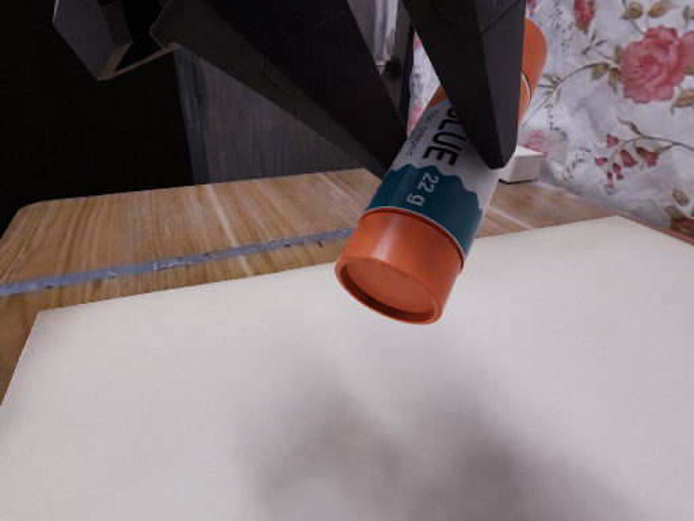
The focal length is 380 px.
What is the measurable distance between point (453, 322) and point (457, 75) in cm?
23.6

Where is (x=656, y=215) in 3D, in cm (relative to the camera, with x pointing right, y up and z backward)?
(41.5, 6.1, -51.3)

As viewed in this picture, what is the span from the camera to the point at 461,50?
0.235ft

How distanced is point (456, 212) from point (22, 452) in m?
0.234

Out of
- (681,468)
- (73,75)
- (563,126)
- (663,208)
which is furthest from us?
(73,75)

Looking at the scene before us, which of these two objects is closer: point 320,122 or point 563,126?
point 320,122

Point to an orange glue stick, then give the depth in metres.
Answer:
(416,236), 0.082 metres

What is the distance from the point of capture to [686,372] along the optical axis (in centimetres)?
25.5

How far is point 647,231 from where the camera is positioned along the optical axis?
17.91 inches

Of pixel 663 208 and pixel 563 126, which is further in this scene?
pixel 563 126

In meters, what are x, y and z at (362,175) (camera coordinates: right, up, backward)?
(0.026, 0.139, -0.629)

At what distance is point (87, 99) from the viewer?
1.415 meters

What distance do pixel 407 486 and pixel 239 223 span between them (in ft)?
1.143

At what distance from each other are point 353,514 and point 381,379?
0.080m

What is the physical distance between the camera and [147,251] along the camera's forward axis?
38.7 centimetres

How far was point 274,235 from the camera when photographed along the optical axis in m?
0.430

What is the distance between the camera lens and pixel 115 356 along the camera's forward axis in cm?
24.3

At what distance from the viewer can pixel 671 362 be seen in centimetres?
26.2
